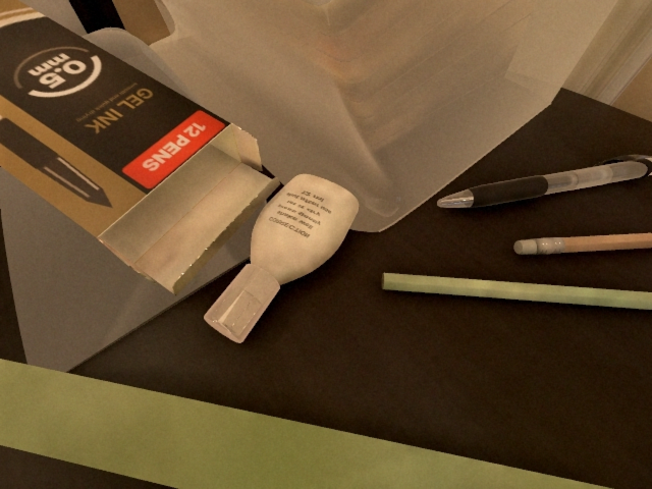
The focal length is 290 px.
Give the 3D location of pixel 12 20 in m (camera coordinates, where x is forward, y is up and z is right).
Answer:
(0.138, 0.106, -0.148)

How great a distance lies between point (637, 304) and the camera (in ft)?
0.377

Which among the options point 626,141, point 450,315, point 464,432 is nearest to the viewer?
point 464,432

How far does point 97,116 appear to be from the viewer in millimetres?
117

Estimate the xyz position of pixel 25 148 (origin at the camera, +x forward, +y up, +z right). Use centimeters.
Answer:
(10.8, 3.6, -11.1)

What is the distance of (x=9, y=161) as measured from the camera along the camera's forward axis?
10.5 centimetres

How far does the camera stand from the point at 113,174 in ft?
0.347

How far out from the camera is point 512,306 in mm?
120

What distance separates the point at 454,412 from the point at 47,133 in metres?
0.180

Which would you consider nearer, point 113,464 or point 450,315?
point 113,464

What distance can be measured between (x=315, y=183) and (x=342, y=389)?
84 mm

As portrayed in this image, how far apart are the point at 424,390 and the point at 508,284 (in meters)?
0.055

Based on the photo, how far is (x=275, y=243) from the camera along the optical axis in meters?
0.113

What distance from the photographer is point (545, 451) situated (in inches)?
3.64

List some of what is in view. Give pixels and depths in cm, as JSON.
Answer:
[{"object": "tan pencil", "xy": [646, 239], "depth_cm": 13.1}, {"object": "white bottle", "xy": [294, 213], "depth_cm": 12.1}, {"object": "green pencil", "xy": [468, 288], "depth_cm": 11.7}, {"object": "black grip pen", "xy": [562, 180], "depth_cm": 14.8}]

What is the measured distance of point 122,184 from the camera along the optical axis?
104 millimetres

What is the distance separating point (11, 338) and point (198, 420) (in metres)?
0.106

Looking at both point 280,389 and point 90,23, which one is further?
point 90,23
